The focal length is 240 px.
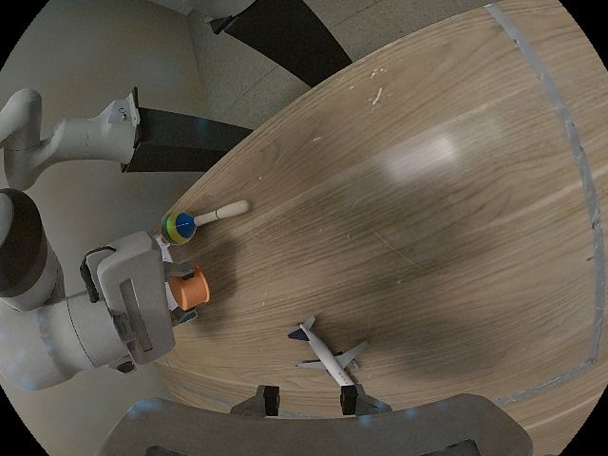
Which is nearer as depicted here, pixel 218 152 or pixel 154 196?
pixel 218 152

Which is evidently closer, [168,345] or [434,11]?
[168,345]

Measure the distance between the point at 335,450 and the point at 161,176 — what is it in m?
1.339

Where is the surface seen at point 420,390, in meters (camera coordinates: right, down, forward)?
(0.152, 0.213, 0.229)

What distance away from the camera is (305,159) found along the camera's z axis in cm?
26.3

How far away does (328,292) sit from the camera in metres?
0.275

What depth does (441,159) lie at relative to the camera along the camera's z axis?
19.2 centimetres

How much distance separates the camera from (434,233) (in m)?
0.207

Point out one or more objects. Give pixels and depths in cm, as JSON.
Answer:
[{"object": "toy plane", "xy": [338, 363], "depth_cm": 26.8}, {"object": "orange cup", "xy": [199, 294], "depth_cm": 27.8}, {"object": "maraca", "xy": [171, 233], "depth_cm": 33.9}]

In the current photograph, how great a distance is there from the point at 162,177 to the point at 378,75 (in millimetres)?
1231

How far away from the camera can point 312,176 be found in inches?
10.33

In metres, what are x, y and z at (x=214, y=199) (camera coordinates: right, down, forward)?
(-0.141, -0.044, 0.350)

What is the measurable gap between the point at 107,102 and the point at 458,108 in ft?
5.058

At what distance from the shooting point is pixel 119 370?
19.1cm

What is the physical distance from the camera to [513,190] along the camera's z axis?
0.523 feet

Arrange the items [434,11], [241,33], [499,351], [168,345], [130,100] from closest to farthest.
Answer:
[499,351] < [168,345] < [241,33] < [130,100] < [434,11]

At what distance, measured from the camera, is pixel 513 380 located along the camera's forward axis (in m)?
0.164

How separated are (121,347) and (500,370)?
432 mm
